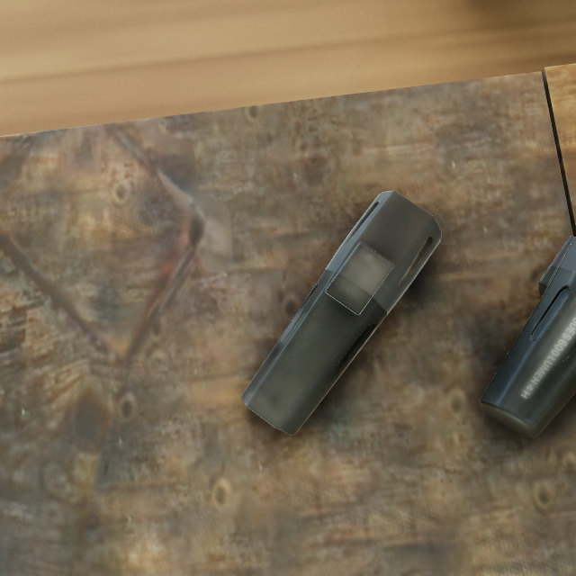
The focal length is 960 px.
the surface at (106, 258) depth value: 0.409 m
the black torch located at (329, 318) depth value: 0.370 m
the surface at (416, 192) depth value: 0.410 m
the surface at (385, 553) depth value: 0.374 m
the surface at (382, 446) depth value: 0.384 m
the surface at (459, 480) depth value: 0.380 m
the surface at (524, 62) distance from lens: 1.236 m
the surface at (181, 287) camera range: 0.405 m
